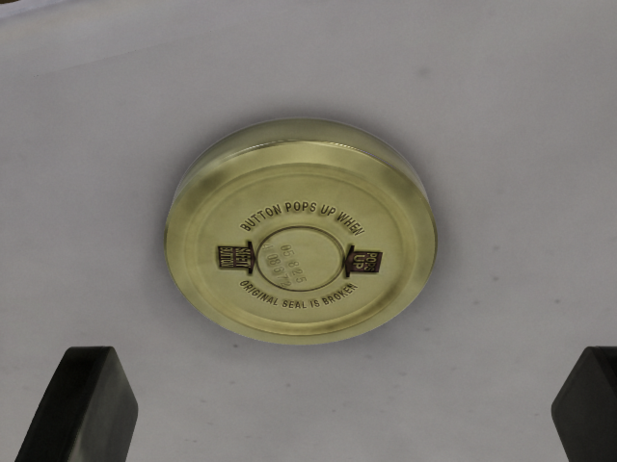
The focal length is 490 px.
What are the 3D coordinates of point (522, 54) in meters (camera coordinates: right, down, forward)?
(0.043, -0.036, 0.099)

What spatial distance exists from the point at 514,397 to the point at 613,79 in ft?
0.39

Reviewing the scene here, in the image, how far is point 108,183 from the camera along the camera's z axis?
0.12 meters

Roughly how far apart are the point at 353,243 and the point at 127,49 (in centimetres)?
6.3

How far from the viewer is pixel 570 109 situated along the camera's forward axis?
0.350ft

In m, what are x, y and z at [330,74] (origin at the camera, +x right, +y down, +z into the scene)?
(0.004, -0.032, 0.101)

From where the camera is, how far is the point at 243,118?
0.11 m

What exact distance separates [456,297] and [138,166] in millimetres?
94

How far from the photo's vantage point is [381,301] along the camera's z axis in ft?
0.42

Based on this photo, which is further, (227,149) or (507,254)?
(507,254)

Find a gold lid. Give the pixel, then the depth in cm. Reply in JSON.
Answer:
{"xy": [280, 220], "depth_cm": 11.2}

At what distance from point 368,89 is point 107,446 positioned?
0.08 metres

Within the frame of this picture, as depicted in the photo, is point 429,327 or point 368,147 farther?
point 429,327

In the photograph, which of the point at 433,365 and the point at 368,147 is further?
the point at 433,365

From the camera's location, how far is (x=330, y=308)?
131 mm

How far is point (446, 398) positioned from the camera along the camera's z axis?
17.7 centimetres

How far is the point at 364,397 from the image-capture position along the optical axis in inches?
6.92

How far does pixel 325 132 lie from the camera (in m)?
0.10
